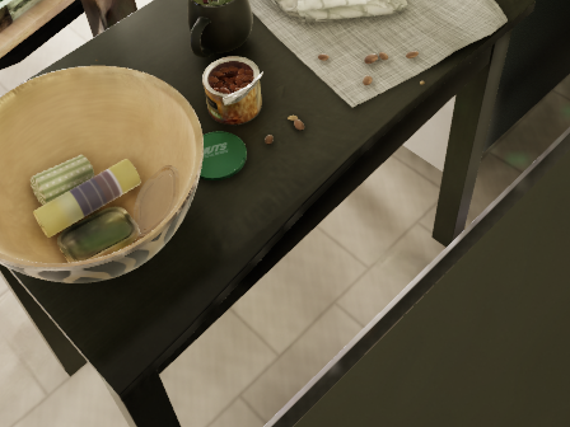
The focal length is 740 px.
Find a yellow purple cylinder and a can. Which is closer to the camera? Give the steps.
Yellow purple cylinder: at (66, 207), depth ≈ 95.3 cm
Can: at (247, 107), depth ≈ 109.2 cm
Depths: 95.3 < 109.2
Closer to the camera: yellow purple cylinder
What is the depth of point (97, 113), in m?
1.028
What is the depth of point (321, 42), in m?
1.214
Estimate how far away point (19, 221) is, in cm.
96.5
